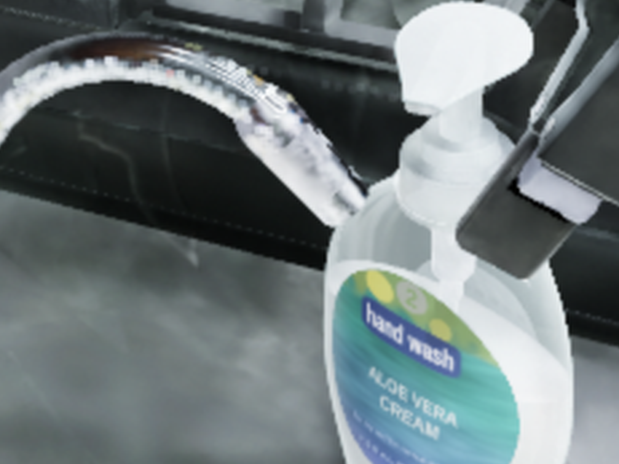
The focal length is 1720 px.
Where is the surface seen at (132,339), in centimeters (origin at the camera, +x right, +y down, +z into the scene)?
(-6.1, 3.7, 59.3)

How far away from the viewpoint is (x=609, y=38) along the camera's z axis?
36.9 centimetres

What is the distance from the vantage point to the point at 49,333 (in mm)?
596

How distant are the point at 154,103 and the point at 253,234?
60mm

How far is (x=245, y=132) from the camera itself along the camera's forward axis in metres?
0.304

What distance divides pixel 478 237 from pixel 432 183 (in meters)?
0.041

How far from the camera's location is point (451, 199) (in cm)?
44.0

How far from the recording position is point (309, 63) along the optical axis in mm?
583

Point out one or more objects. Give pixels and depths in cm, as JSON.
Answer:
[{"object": "hand soap bottle", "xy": [451, 425], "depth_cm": 47.7}]

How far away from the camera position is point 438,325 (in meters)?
0.462

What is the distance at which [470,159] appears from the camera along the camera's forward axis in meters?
0.439

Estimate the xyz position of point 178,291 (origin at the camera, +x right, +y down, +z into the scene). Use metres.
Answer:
(-0.047, 0.021, 0.615)

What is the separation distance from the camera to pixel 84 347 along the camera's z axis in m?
0.590
